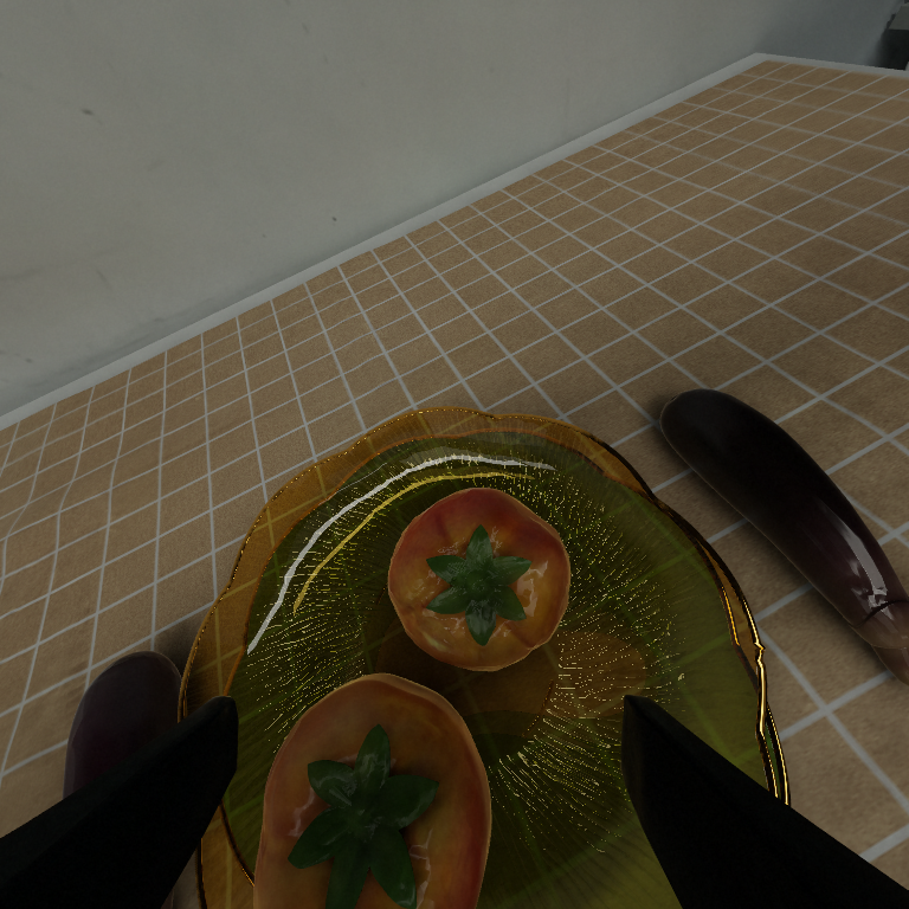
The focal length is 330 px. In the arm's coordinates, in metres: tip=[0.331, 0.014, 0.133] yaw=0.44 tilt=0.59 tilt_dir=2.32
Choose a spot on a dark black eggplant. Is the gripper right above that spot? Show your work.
Dark black eggplant: at (784, 485)
Spot straight below the gripper: (480, 689)
Error right in the image ≈ 0.156 m
Error up in the image ≈ 0.087 m
Image right, in the arm's axes = (cos(yaw), sin(yaw)) = (cos(0.44), sin(0.44)) = (0.905, 0.426)
Image up, in the arm's axes = (-sin(yaw), cos(yaw)) = (-0.426, 0.905)
Move = error right × image right + error up × image up = 0.156 × (0.905, 0.426) + 0.087 × (-0.426, 0.905) = (0.104, 0.145) m
New position = tip + move = (0.331, 0.014) + (0.104, 0.145) = (0.435, 0.159) m
Distance to move = √(0.104² + 0.145²) = 0.178 m
Lined up (within 0.02 m)? 0.178 ≥ 0.02, so no
